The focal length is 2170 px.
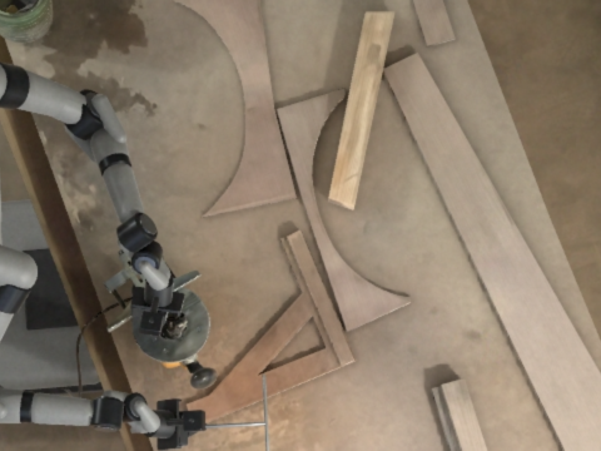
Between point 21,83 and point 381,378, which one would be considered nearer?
point 21,83

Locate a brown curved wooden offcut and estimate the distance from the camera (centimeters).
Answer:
[253, 177], 480.7 centimeters

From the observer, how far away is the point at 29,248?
210.53 inches

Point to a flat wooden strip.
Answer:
(431, 30)

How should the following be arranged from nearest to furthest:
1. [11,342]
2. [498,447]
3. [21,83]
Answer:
1. [21,83]
2. [498,447]
3. [11,342]

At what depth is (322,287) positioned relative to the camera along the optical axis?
15.541 feet

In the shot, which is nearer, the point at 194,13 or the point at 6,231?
the point at 194,13

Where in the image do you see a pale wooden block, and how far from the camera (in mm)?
(364, 60), 4836 mm

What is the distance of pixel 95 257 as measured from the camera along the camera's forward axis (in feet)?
15.624

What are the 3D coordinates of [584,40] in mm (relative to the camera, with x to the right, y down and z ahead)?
(748, -487, 5725)

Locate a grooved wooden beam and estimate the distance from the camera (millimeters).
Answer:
[453,416], 4662 millimeters

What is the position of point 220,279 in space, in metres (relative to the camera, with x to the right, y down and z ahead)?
(-0.175, 0.120, 4.758)

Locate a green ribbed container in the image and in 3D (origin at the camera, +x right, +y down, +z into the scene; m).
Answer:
(39, 16), at (-0.571, -0.456, 4.734)

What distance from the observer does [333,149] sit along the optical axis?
4832 millimetres

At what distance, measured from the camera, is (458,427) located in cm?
465.7

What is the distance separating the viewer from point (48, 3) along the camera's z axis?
472.9 cm

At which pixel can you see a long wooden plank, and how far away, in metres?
(495, 254), 4.770 metres

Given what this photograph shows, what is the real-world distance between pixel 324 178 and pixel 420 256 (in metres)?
0.273

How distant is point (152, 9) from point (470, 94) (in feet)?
2.437

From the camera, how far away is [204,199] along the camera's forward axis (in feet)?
15.743

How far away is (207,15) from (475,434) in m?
1.116

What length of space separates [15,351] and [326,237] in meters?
0.953

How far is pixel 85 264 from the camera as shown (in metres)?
4.802
